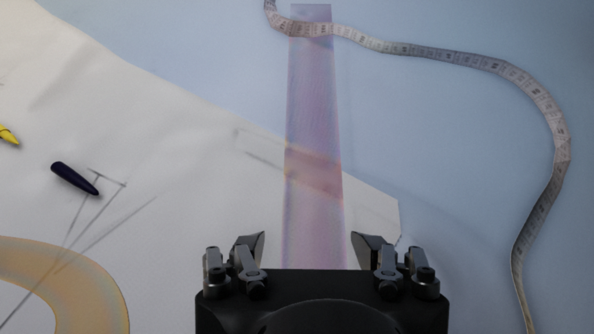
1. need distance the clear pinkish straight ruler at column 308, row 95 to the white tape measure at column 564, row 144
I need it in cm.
25.0 cm
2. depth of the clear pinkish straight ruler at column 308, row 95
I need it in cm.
32.2 cm
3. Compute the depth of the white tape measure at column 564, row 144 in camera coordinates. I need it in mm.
294 mm
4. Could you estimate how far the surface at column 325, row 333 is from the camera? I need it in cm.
7.2 cm
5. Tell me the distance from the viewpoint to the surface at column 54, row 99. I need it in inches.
12.5 in
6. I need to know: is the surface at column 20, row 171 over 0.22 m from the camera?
yes
